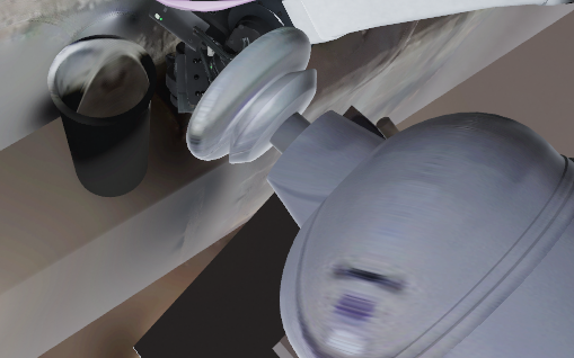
The distance separating the spot at [475, 282] and the black open cylinder at [99, 143] is roughly 0.419 metres.
The depth of the spot at [429, 221] is 0.221 metres.
The black open cylinder at [99, 143] and the spot at [191, 21] differ in depth, and the closer of them is the spot at [191, 21].
From the camera's viewpoint, the farther of the spot at [272, 236] and the spot at [571, 270] is the spot at [272, 236].
Looking through the camera, the spot at [475, 282] is about 0.217 metres away.
